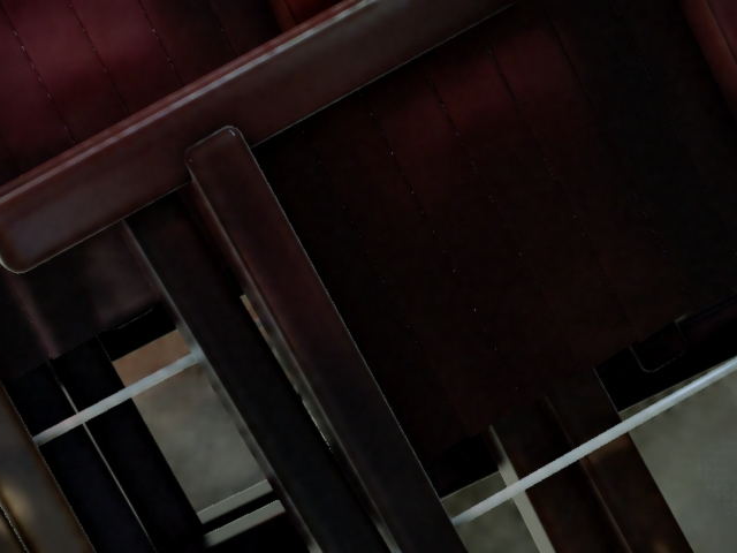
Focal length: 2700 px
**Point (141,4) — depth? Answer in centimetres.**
The depth of point (141,4) is 97.8 centimeters.

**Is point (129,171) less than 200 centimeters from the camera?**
Yes.

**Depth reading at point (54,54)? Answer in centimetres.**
The depth of point (54,54) is 97.3 centimeters.

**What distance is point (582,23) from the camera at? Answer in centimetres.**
The camera depth at point (582,23) is 95.0 centimeters.

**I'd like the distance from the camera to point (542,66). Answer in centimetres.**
The z-distance from the camera to point (542,66) is 94.8 centimeters.

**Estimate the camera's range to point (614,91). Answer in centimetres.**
The camera sees point (614,91) at a depth of 95.7 centimeters.

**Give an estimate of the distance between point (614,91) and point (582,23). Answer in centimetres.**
The distance of point (614,91) from point (582,23) is about 2.7 centimeters.

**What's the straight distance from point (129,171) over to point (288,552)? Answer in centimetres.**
The 3D distance between point (129,171) and point (288,552) comes to 22.7 centimeters.

